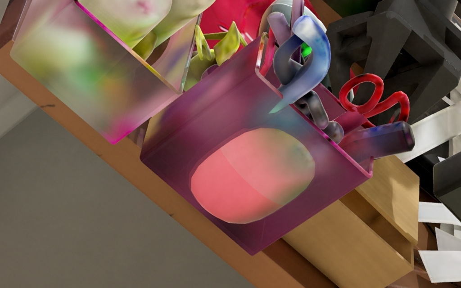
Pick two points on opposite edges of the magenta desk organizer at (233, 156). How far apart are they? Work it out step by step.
Actual size ≈ 10.5 cm
Edges: (142, 162), (243, 37)
Apparent size = √((243 - 142)² + (162 - 37)²) = 161 px
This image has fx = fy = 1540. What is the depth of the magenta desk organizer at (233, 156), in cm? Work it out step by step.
Depth = focal length · actual size / apparent size = 1540 · 10.5 / 161 = 100.4 cm
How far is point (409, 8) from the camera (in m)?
0.992
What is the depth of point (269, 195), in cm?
93.9
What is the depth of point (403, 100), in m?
0.946
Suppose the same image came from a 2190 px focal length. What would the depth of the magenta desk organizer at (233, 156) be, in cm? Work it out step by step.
Depth = focal length · actual size / apparent size = 2190 · 10.5 / 161 = 142.8 cm
